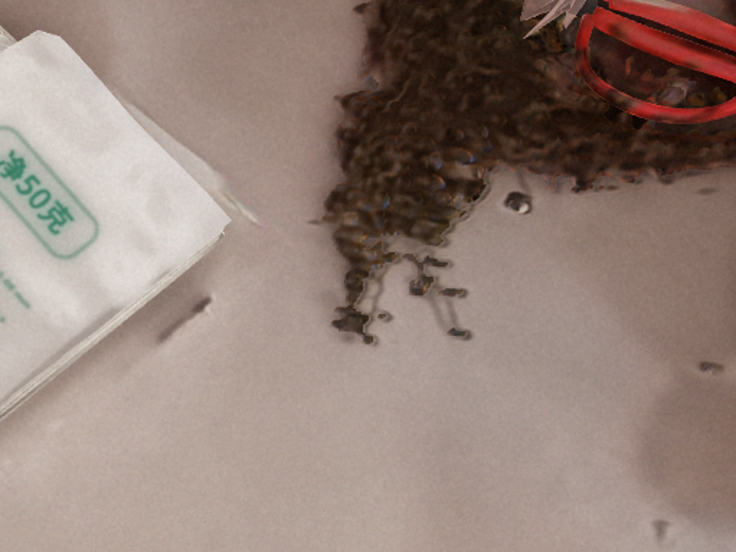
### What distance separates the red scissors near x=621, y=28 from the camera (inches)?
46.3 inches

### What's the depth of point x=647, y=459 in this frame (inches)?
44.7 inches

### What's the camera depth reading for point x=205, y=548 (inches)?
43.4 inches

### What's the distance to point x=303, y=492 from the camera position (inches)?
43.8 inches

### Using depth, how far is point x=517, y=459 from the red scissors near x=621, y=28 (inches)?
8.1 inches

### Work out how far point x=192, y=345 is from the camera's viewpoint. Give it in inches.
44.4 inches

